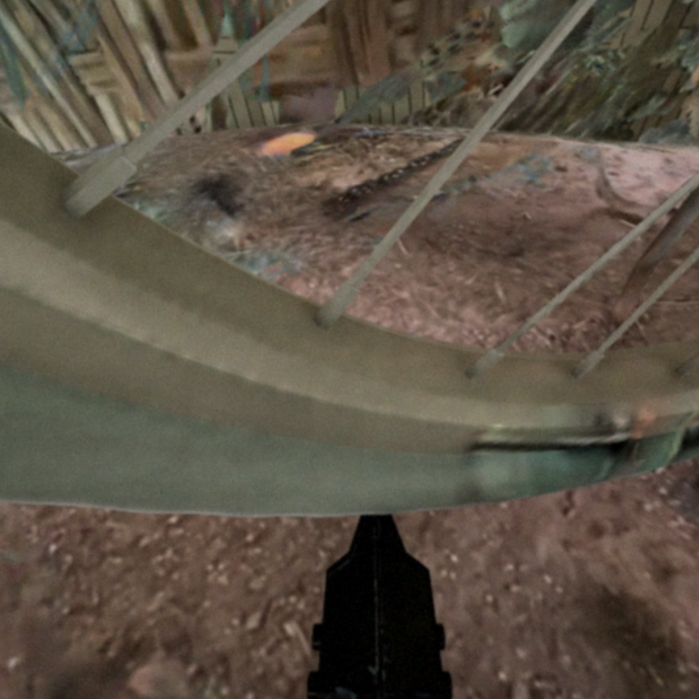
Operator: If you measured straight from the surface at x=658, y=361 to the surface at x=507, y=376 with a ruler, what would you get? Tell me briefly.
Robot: Somewhere around 7.6 cm.
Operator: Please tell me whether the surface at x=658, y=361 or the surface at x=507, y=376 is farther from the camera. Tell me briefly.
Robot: The surface at x=658, y=361, I'd say.
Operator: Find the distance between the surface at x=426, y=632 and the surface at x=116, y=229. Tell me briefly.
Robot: Just about 9.3 cm.
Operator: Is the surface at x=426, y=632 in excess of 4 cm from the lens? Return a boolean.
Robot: true
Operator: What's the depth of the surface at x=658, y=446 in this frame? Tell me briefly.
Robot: About 16.5 cm.
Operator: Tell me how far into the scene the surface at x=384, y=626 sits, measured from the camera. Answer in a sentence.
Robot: Its depth is about 10.1 cm.
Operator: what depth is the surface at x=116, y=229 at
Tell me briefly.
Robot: 6.5 cm from the camera.
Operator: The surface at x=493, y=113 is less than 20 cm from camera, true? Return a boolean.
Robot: true
